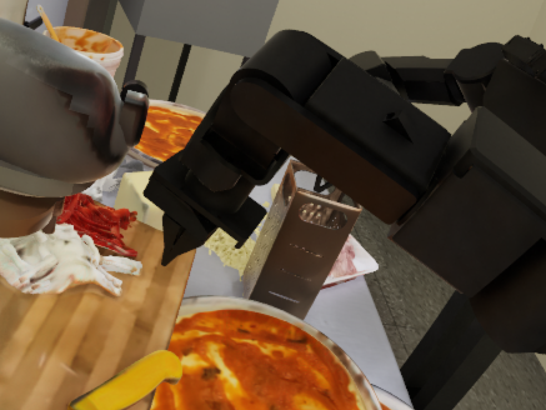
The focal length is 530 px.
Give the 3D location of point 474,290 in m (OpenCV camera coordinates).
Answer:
(0.148, 0.062, 0.367)

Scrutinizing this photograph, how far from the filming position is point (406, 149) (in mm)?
358

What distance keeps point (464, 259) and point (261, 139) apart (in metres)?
0.18

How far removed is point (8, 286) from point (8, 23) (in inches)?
9.71

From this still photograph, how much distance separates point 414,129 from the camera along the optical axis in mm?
365

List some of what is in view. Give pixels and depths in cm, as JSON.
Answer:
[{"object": "metal box grater", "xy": [297, 279], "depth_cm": 75.7}]

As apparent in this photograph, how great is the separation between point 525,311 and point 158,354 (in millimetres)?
315

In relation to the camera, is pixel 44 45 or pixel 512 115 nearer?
pixel 44 45

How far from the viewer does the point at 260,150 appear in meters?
0.42

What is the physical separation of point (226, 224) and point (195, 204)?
32mm

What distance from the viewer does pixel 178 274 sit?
1.966ft

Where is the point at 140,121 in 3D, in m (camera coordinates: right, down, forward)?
(-0.099, -0.062, 0.386)

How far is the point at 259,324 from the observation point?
0.71 metres

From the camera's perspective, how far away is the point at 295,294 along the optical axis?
0.77 metres

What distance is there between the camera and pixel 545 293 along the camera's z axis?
1.105 feet

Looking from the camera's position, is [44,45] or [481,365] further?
[481,365]

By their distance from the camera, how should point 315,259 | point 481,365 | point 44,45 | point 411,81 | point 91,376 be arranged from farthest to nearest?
point 411,81, point 481,365, point 315,259, point 91,376, point 44,45

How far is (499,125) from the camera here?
1.195 feet
